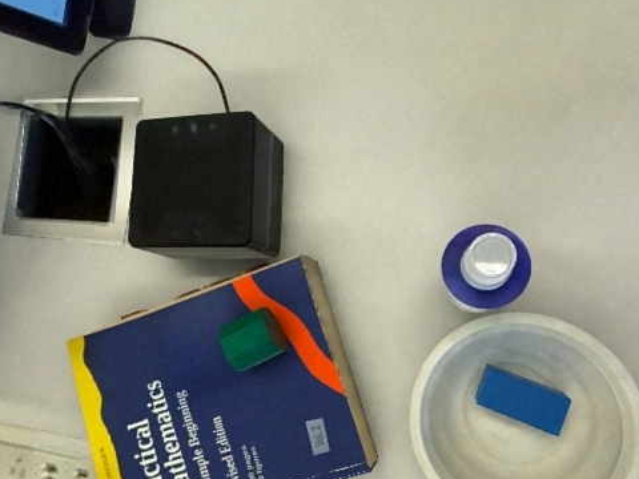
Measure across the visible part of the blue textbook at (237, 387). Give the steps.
Physical span ~ 24.7 cm
Endpoints: (86, 428), (347, 359)
Span in pixels = sqrt((347 - 86)**2 + (428 - 359)**2) = 270 px
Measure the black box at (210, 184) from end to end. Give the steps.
Physical span ~ 13.6 cm
Endpoints: (131, 184), (283, 184)
Span in pixels = 283 - 131 = 152 px
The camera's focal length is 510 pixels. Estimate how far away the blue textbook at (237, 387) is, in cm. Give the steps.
Depth = focal length * physical span / span in pixels = 510 * 24.7 / 270 = 46.7 cm
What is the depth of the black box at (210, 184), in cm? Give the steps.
Depth = focal length * physical span / span in pixels = 510 * 13.6 / 152 = 45.6 cm
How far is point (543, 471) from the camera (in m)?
0.39
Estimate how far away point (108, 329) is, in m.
0.47
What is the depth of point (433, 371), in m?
0.38
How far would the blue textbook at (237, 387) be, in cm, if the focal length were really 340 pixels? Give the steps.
Depth = focal length * physical span / span in pixels = 340 * 24.7 / 270 = 31.1 cm
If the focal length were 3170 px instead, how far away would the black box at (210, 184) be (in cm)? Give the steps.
Depth = focal length * physical span / span in pixels = 3170 * 13.6 / 152 = 283.6 cm
